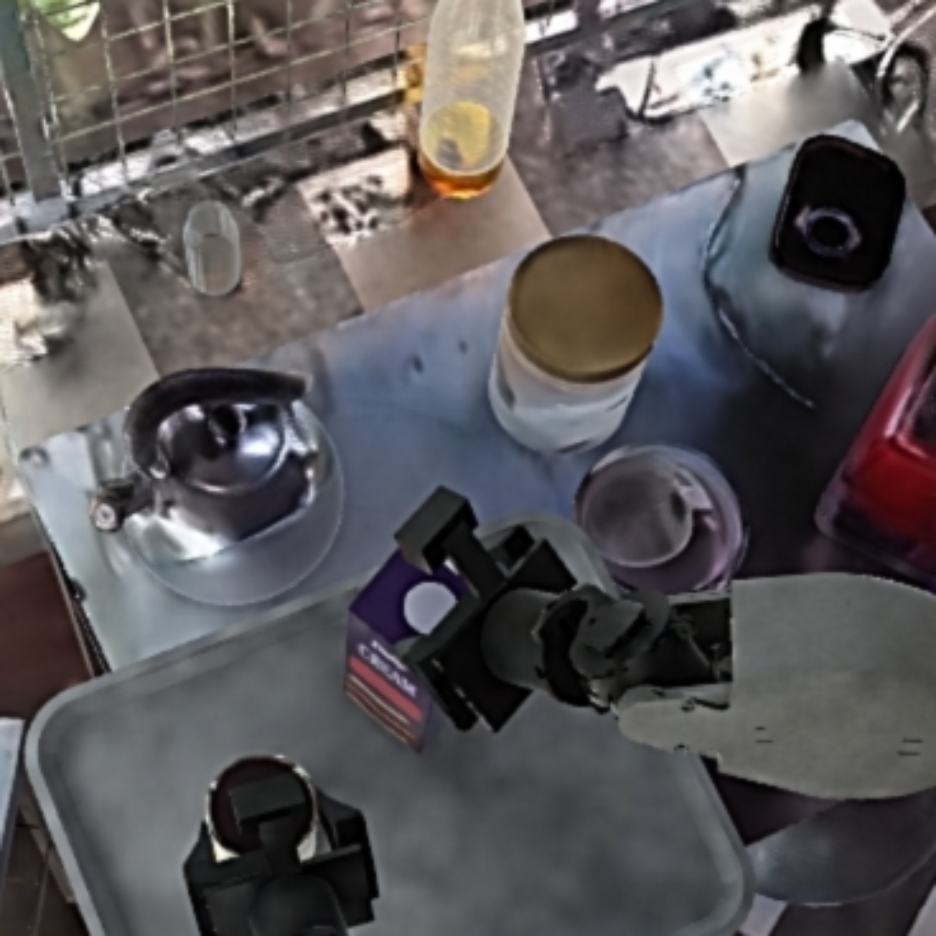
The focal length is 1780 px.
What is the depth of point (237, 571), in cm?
144.0
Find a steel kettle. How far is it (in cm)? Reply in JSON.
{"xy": [296, 525], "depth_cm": 144.0}
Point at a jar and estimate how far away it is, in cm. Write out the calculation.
Location: (543, 403)
Edges: (491, 369), (623, 414)
Apparent span = √((623 - 491)² + (414 - 369)²) = 139 px
Physical span ≈ 11.9 cm
Distance = focal length · physical span / apparent span = 1780 · 11.9 / 139 = 152.4 cm
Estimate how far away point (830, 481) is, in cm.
154.7
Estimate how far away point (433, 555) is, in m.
1.008
